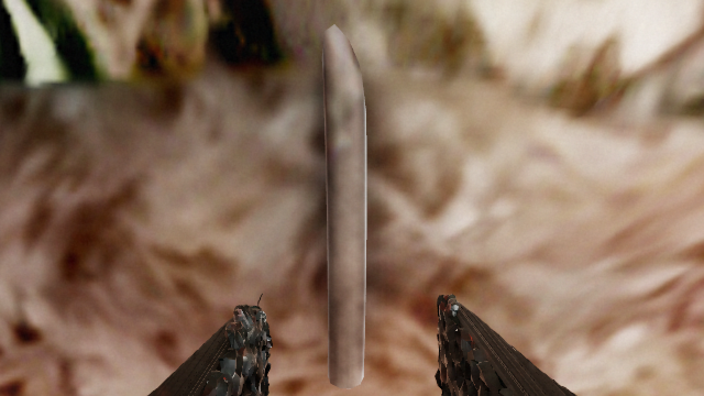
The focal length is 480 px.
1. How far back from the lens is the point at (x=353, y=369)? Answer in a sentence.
The estimated depth of the point at (x=353, y=369) from the camera is 11.3cm.
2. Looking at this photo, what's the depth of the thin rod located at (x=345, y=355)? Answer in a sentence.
The image puts the thin rod located at (x=345, y=355) at a depth of 11.1cm.
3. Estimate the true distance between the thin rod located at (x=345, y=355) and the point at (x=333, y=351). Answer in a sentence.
The segment joining the thin rod located at (x=345, y=355) and the point at (x=333, y=351) has a length of 0.3cm.
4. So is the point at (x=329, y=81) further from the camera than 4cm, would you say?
Yes.
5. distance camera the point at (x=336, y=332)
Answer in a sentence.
The point at (x=336, y=332) sits 11.0cm from the camera.
